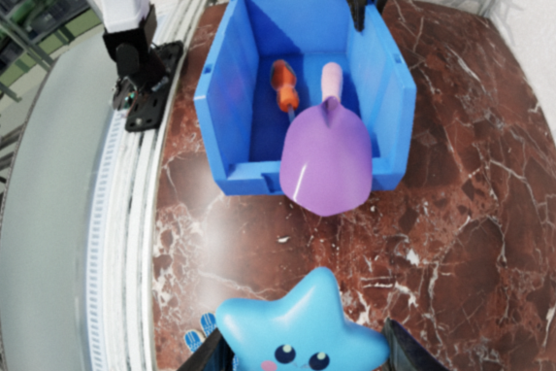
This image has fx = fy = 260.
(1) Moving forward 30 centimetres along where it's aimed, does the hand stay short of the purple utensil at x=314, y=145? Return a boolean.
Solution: False
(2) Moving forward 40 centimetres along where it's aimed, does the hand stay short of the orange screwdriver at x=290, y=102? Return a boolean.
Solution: False
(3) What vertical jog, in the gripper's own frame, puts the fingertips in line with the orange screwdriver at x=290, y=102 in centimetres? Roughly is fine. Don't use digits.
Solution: Eight centimetres up
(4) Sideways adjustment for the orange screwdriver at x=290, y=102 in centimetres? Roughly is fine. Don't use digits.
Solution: One centimetre to the left
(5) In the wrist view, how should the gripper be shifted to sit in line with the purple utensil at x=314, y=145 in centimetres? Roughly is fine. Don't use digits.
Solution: One centimetre to the right, five centimetres up
